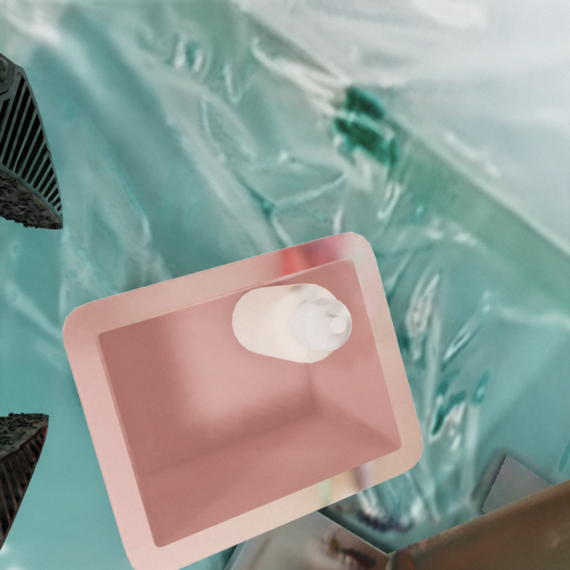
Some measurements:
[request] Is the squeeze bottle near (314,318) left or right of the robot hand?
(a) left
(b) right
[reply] b
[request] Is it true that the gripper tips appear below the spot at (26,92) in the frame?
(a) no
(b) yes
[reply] b
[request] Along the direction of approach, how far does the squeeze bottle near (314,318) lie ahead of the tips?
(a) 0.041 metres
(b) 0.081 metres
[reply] b
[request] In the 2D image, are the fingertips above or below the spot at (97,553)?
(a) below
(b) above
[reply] b
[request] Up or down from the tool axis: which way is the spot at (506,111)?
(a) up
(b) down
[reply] a
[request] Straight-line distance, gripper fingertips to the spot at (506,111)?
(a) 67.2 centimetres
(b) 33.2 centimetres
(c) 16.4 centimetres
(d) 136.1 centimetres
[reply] b
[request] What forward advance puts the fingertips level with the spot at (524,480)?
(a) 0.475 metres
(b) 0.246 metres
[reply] b
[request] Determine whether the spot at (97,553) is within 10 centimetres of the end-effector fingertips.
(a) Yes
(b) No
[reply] b
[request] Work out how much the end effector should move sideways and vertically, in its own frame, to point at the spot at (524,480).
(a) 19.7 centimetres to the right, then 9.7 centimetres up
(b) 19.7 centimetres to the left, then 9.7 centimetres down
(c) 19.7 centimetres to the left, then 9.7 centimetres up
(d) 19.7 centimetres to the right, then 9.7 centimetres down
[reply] d
